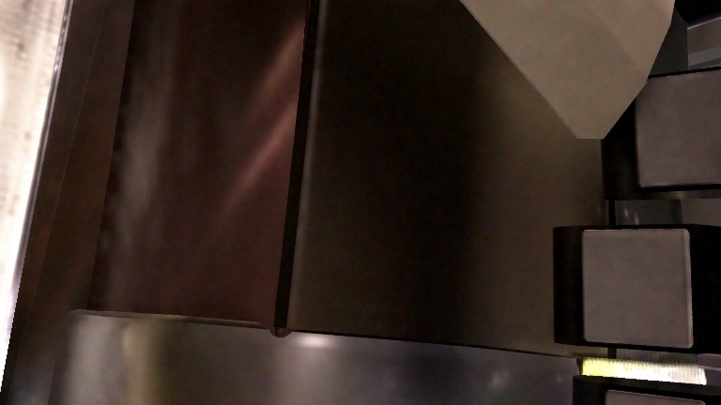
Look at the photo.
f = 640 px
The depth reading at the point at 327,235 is 0.160 m.
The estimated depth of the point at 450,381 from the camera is 0.178 m.
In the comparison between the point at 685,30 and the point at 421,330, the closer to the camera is the point at 421,330.
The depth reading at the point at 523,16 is 0.136 m.
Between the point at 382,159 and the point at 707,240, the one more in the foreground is the point at 707,240.
